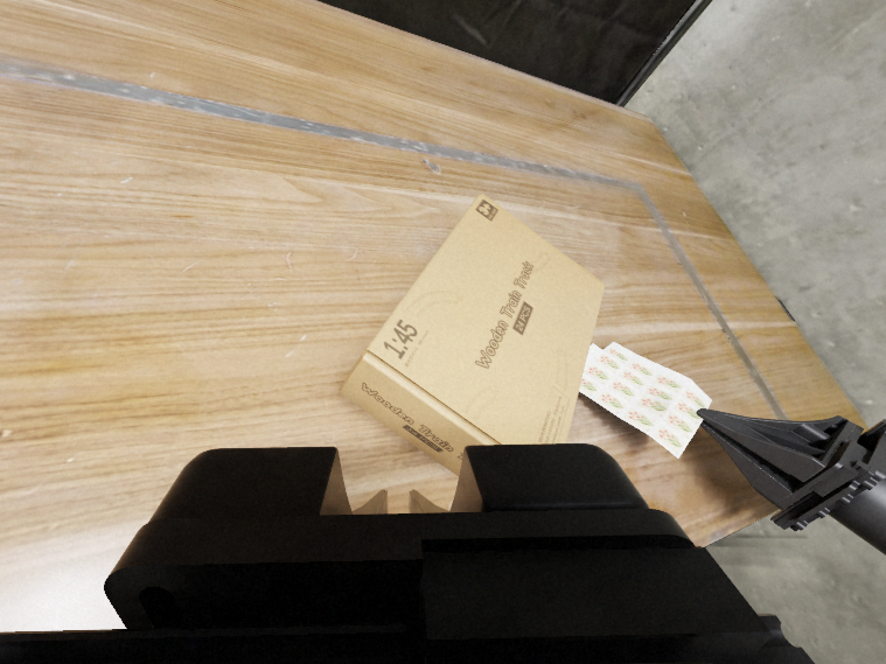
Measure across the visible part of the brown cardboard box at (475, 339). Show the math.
Actual size ~ 14.2 cm
Edges: (407, 290), (574, 411)
Size in the image = sqrt((574 - 407)**2 + (411 - 290)**2) = 206 px
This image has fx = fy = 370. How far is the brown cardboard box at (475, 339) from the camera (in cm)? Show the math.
Depth = focal length * actual size / size in the image = 370 * 14.2 / 206 = 25.5 cm
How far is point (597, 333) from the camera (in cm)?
41.7
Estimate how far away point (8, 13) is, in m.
0.313
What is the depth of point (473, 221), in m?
0.310
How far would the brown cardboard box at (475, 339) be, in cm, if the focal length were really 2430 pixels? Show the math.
Depth = focal length * actual size / size in the image = 2430 * 14.2 / 206 = 167.5 cm
